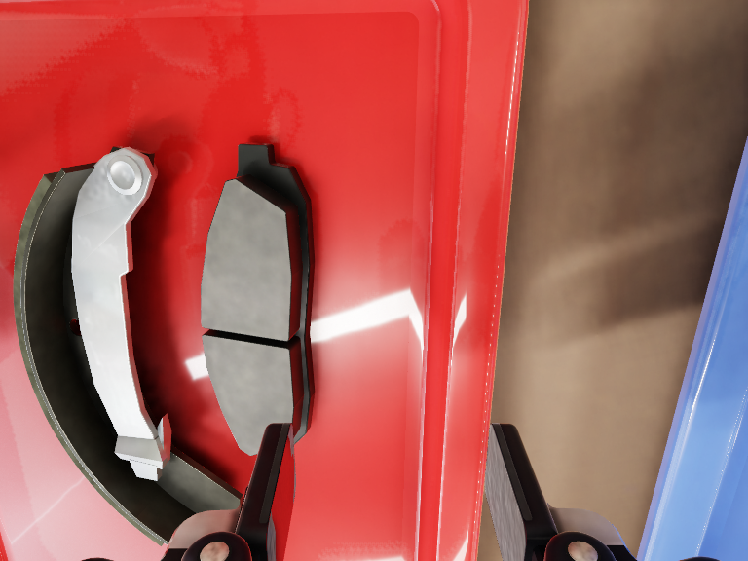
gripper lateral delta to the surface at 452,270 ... Right 1.7 cm.
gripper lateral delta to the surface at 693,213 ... Right 8.5 cm.
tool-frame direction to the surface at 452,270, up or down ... Up.
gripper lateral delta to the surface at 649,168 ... Right 7.2 cm.
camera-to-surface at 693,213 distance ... 15.2 cm.
